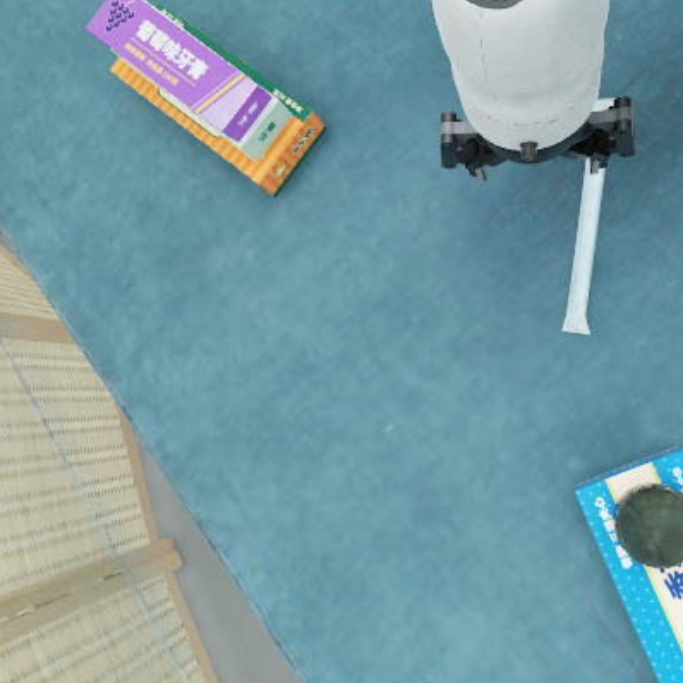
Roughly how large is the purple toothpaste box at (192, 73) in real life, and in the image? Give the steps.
Real size ≈ 18.8 cm
Edges: (102, 5), (255, 120)
Apparent size = √((255 - 102)² + (120 - 5)²) = 191 px
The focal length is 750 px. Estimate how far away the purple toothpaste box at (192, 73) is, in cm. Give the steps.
Distance from the camera = focal length × real size / apparent size = 750 × 18.8 / 191 = 73.8 cm
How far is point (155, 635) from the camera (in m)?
1.399
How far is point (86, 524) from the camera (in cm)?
136.7
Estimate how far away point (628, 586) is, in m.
0.604
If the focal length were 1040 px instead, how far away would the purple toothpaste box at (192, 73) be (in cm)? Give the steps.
Distance from the camera = focal length × real size / apparent size = 1040 × 18.8 / 191 = 102.4 cm
